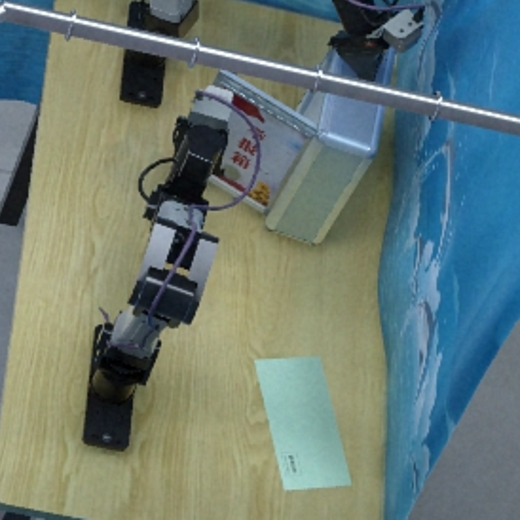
* **the green envelope z distance from camera:** 3.48 metres
* **the green envelope len:** 0.21 metres
